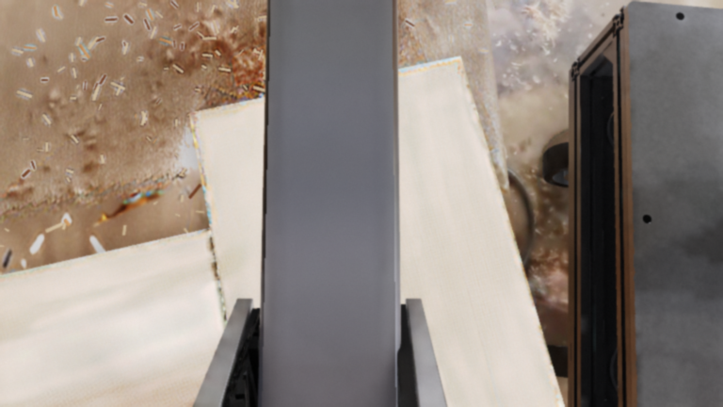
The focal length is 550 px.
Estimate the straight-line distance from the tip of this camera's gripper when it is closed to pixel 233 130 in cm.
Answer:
16.8

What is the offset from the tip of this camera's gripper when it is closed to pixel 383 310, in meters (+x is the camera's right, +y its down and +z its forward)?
(0.013, -0.010, -0.021)

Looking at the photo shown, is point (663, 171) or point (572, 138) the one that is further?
point (572, 138)

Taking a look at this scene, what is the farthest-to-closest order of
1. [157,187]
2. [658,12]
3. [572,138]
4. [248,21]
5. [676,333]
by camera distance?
1. [572,138]
2. [658,12]
3. [676,333]
4. [248,21]
5. [157,187]

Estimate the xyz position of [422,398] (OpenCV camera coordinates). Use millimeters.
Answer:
(12, 37, 106)

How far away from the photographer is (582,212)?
72.1cm

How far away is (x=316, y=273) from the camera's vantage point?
11.9 cm

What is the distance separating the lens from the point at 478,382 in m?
0.258

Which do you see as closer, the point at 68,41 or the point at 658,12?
the point at 68,41

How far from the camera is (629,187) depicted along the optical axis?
0.597 m

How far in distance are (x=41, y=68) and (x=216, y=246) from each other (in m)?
0.157

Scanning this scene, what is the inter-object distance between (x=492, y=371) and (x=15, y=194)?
0.266 m

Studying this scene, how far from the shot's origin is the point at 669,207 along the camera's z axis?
1.924 ft

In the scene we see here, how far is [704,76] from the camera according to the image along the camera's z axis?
0.620 m

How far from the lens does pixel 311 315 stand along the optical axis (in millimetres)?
118

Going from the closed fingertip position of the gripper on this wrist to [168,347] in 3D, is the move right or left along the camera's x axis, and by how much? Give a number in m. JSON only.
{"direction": "left", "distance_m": 0.083}

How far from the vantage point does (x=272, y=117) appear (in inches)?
4.88

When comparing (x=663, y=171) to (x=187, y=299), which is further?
(x=663, y=171)

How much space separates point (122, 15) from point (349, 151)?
0.263 meters

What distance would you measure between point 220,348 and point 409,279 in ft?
0.517

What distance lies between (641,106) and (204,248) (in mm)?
529

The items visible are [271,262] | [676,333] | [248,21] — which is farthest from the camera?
[676,333]

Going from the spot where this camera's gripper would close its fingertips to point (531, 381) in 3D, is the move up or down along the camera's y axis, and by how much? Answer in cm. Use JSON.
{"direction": "down", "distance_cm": 5.1}

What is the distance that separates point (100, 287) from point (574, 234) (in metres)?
0.622

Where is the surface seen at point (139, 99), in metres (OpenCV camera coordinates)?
(-0.126, -0.059, 0.314)

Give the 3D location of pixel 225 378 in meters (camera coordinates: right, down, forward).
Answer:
(-0.027, 0.035, 0.111)

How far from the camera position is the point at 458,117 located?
285mm
